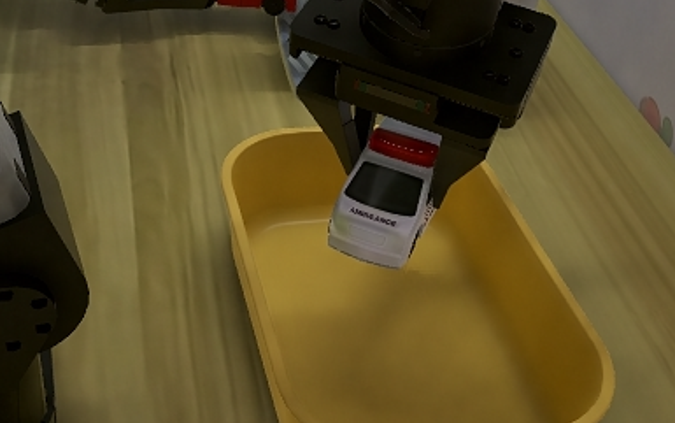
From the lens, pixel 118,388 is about 461 mm away.
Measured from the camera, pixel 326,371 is 484 mm away.
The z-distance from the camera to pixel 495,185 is 534 mm.
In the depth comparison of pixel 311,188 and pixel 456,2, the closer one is pixel 456,2.
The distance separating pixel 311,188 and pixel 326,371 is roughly 135 mm.
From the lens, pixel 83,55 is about 708 mm away.
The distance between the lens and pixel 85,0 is 699 mm.
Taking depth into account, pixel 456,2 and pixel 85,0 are 429 mm apart.
